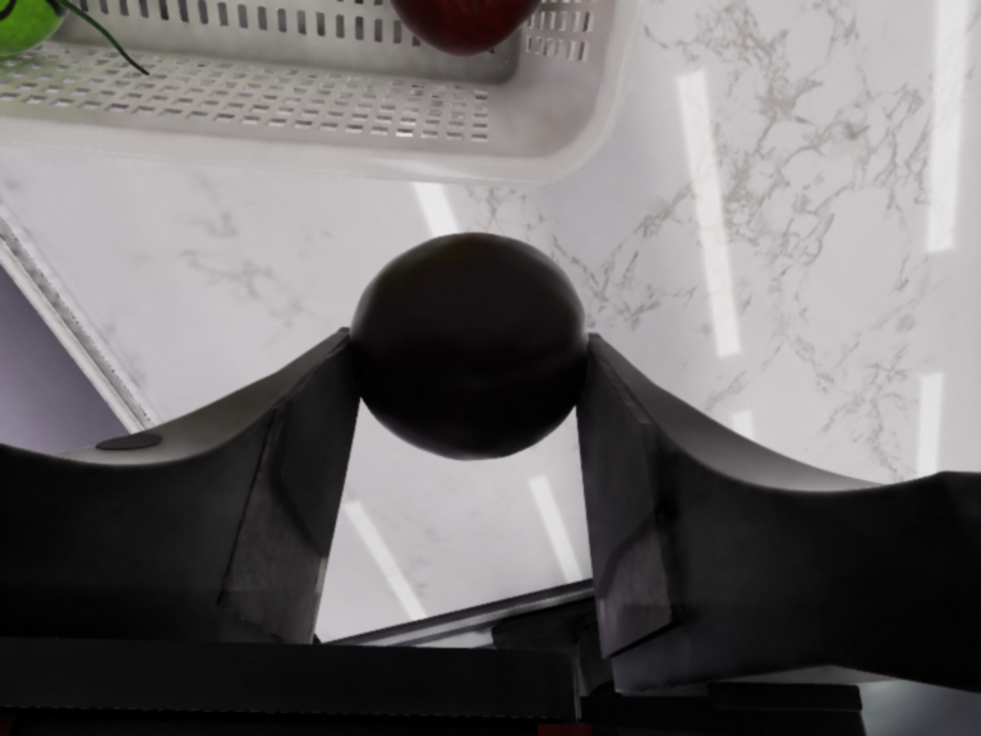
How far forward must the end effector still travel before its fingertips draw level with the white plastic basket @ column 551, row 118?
Looks like 14.0 cm.
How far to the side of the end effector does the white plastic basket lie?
My estimate is 2.9 cm to the right.
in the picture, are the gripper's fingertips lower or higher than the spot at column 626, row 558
In the picture, the gripper's fingertips appear higher than the spot at column 626, row 558.
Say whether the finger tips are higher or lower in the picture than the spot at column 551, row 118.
In the picture, the finger tips appear lower than the spot at column 551, row 118.
